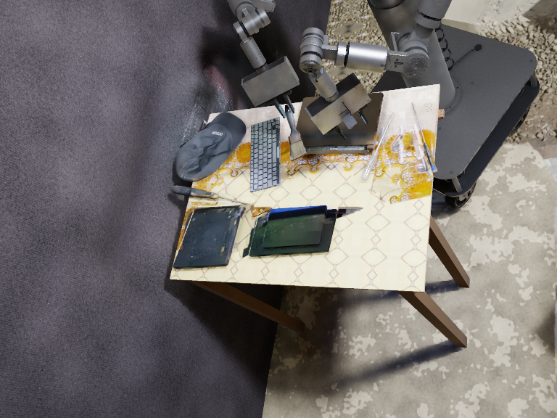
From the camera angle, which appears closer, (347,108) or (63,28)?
(347,108)

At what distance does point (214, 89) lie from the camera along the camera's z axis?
6.794ft

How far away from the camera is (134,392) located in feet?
5.476

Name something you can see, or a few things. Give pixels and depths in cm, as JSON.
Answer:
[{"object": "clear handled screwdriver", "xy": [369, 170], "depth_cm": 155.5}, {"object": "dark grey cap", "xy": [212, 141], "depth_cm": 187.3}, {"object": "paintbrush", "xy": [299, 146], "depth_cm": 160.5}, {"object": "grey handled screwdriver", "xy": [203, 194], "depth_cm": 180.8}, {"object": "grey laptop keyboard", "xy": [267, 154], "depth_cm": 176.8}]

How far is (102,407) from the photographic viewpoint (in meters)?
1.569

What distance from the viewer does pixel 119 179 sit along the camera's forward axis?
1699mm

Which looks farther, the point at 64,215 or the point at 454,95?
the point at 454,95

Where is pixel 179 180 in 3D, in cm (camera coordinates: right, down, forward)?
(-36.2, -10.5, 198.3)

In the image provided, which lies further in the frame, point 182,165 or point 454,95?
point 454,95

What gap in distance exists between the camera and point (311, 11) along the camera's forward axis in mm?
2930

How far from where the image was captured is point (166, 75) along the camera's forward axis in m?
1.859

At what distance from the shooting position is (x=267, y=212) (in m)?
1.663

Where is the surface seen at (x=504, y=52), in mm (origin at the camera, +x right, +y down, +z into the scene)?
(861, -596, 2065)

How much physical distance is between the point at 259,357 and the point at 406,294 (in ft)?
3.592

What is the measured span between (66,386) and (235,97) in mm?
1256

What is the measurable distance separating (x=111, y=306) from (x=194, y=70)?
89.8 centimetres

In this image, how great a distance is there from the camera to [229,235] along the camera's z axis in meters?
1.695

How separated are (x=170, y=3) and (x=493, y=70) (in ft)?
4.009
